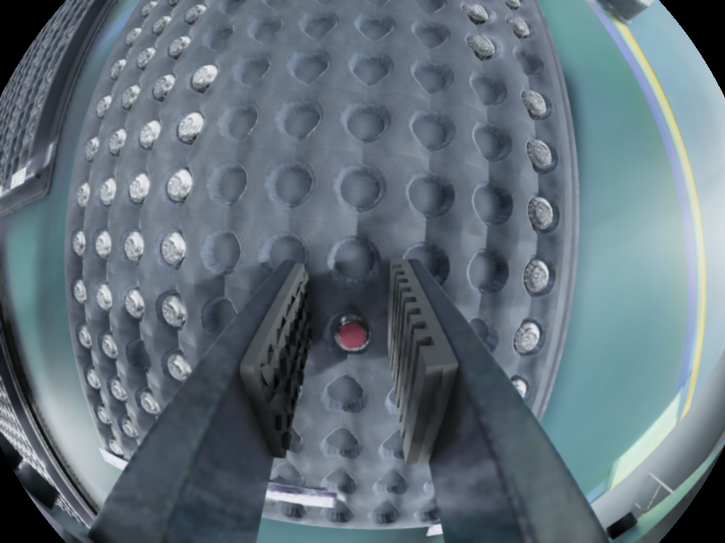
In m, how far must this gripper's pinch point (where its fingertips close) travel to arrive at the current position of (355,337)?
0.009

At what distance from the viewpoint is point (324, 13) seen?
0.065m

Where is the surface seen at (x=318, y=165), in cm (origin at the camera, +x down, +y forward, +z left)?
(-2.7, 6.7, 1.1)

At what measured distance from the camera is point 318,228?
6.9 cm

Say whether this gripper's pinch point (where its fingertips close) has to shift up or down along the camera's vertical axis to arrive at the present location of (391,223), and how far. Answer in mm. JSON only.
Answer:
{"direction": "up", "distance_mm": 20}

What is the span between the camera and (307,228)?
0.069m

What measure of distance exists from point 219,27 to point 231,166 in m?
0.062

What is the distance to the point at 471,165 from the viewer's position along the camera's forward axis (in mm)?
68

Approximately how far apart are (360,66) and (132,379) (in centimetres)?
13.4

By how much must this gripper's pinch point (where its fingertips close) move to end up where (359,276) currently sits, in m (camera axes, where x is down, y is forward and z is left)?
(-0.007, 0.005, -0.002)

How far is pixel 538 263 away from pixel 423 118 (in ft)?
0.180

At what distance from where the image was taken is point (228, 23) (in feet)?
0.210

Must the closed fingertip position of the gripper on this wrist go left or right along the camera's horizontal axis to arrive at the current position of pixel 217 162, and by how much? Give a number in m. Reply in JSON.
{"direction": "left", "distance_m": 0.038}

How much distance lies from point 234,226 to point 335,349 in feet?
0.143

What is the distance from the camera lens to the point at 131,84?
2.51 inches

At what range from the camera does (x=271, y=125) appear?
0.216 feet

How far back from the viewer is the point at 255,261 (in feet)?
0.226

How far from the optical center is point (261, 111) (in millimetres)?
65

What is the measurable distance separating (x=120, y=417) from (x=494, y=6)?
225 millimetres

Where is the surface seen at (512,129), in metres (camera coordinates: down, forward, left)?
(-0.043, 0.067, -0.045)

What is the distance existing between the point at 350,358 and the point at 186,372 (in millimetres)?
54

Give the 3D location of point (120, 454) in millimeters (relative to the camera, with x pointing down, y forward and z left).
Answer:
(89, 76, 118)
